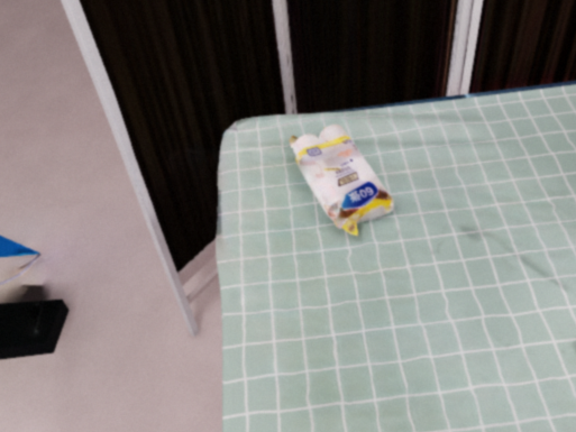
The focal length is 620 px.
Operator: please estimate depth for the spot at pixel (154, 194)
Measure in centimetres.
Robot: 132.6
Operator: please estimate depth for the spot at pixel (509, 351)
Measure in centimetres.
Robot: 77.3
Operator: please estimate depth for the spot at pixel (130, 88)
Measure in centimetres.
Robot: 115.2
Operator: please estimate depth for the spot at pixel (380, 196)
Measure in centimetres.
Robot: 91.0
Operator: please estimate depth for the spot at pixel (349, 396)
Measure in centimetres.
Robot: 75.3
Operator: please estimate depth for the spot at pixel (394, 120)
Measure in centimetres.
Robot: 108.2
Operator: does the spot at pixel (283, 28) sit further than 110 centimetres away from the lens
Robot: yep
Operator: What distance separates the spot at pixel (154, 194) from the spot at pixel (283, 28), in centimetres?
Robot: 48.4
